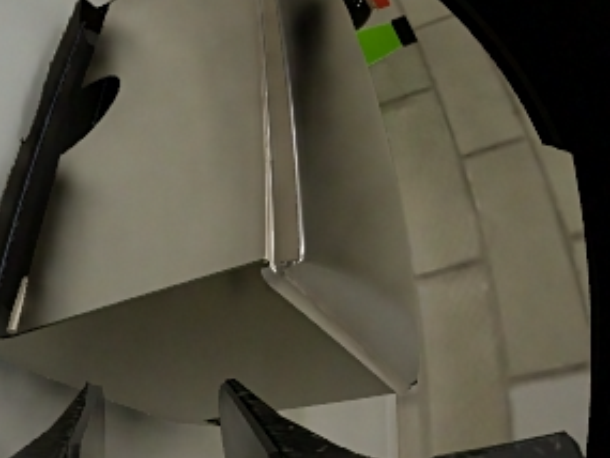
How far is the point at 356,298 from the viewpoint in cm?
15.1

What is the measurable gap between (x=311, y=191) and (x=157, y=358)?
0.293 feet

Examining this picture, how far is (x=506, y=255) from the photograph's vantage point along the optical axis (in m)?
0.409

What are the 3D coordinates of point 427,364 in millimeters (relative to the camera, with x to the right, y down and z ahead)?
(103, 105, 396)

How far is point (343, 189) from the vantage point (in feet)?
0.522

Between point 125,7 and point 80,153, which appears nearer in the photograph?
point 80,153

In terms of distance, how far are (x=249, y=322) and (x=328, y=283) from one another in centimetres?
3.0

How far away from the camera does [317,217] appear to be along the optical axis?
14.1 centimetres

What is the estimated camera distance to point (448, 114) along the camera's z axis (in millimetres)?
505

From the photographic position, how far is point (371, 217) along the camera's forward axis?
0.167 meters

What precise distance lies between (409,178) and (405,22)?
0.510ft

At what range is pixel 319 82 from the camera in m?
0.184

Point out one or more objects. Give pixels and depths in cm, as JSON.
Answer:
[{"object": "silver metallic box", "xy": [349, 178], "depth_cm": 16.6}]

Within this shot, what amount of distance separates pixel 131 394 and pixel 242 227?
0.135 meters

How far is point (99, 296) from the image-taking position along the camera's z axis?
149mm

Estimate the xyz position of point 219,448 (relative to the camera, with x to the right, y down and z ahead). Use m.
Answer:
(-0.055, 0.150, 0.318)
